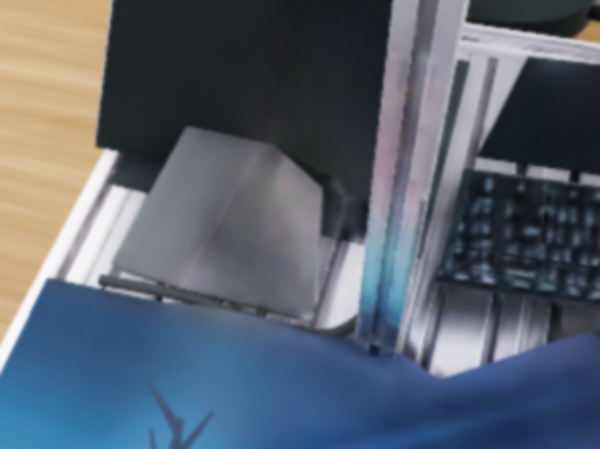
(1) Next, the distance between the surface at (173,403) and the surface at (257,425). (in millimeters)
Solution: 61
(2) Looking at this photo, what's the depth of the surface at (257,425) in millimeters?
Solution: 610
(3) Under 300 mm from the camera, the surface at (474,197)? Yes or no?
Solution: no
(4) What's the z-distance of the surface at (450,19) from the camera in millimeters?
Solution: 365
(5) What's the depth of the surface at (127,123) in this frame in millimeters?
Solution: 706
